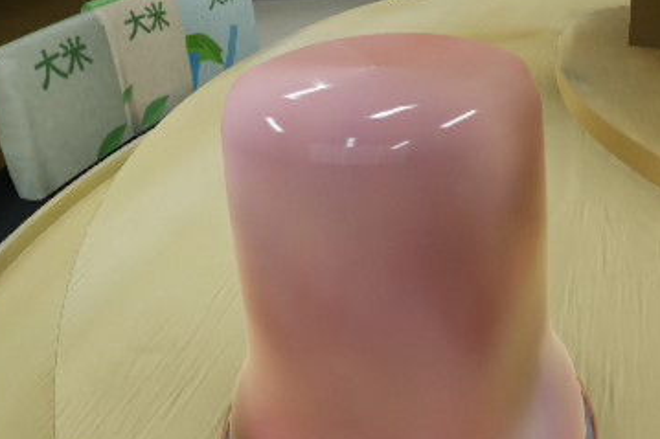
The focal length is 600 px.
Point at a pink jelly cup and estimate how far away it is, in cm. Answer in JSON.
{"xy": [421, 397], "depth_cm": 9.1}
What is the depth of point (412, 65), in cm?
9.0
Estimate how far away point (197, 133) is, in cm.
34.3
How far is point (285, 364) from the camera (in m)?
0.09
